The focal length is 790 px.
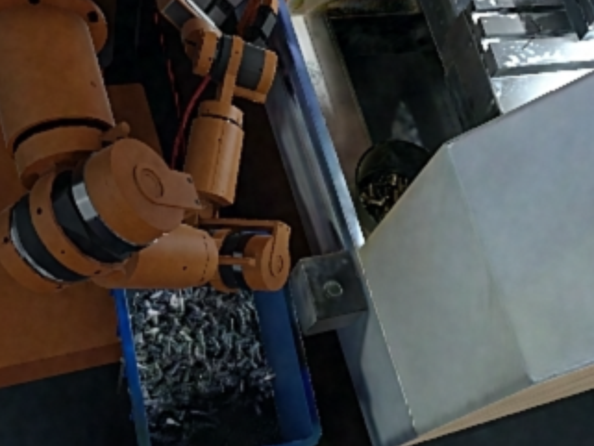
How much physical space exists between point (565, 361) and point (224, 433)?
637 millimetres

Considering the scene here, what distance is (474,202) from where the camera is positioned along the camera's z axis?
0.951 m

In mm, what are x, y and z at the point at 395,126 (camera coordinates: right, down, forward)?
(231, -218, 1854)

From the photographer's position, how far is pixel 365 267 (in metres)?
1.269

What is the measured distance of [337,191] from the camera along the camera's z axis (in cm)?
132.2

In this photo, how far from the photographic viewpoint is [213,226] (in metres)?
1.131

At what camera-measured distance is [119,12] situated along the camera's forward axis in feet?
7.656

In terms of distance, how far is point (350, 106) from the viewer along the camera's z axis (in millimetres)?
1622

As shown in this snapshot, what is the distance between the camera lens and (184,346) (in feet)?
4.403

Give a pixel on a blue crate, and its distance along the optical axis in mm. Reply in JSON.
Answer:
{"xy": [210, 408], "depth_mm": 1309}

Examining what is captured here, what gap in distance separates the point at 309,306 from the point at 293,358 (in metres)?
0.088

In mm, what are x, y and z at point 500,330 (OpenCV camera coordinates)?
(244, 128, 920)

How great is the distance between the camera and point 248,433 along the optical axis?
130.5 centimetres

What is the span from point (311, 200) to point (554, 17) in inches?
20.59

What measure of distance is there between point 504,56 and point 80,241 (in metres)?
0.822
